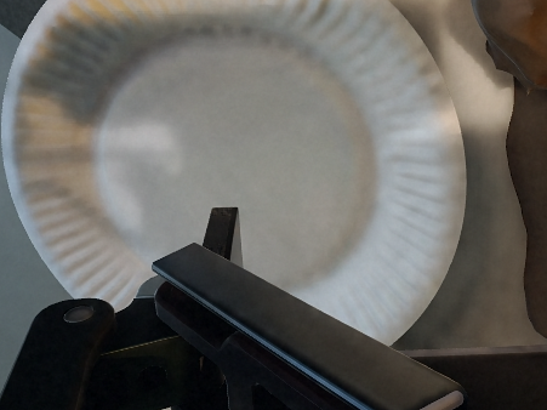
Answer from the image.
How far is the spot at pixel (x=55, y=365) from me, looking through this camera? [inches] 3.7 inches, roughly.
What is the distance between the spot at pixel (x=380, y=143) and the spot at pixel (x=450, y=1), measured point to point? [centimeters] Looks like 7.0 centimeters.
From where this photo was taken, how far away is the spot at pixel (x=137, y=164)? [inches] Estimated at 12.5 inches.
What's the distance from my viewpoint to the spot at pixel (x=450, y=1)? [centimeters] Roughly 25.8 centimeters from the viewpoint.
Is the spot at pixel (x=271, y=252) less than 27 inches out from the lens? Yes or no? Yes.
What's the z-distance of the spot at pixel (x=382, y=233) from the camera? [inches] About 11.9 inches from the camera.
